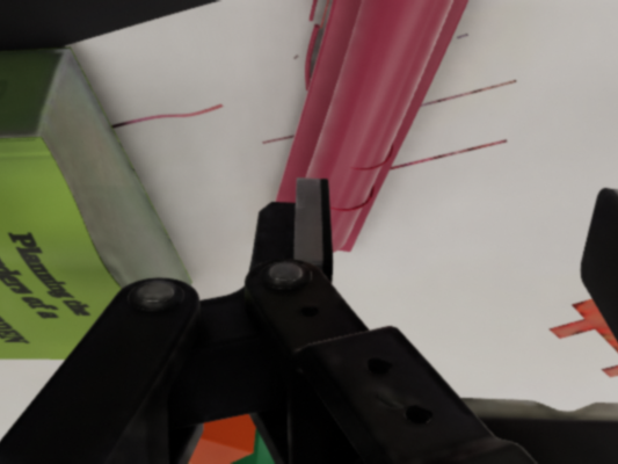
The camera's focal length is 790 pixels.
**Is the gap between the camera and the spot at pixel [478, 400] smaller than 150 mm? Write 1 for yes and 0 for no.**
1

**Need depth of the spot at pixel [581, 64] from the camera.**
~292 mm

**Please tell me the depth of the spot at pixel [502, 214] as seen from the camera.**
~371 mm

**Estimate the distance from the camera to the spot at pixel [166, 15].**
~282 mm

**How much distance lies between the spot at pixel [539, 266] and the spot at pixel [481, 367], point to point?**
~123 mm

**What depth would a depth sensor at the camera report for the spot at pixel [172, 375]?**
~102 mm

